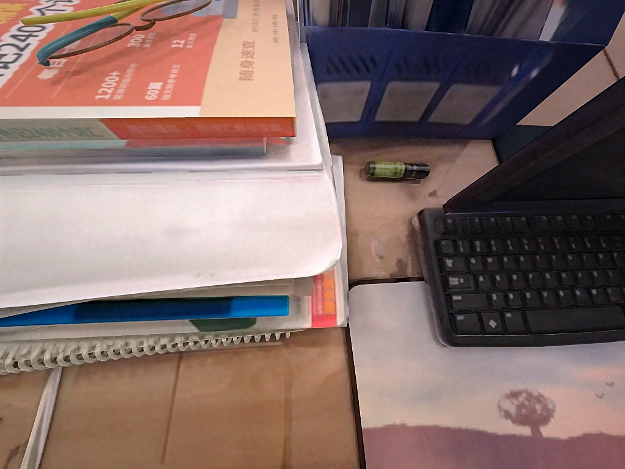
The z-distance from the camera to the green black marker at column 420, row 169 is 10.3 in.
The range from the camera to pixel column 20, row 276 is 4.4 in.
Of pixel column 464, row 203 and pixel column 129, row 221, the more distant from the viewpoint is pixel column 464, row 203.
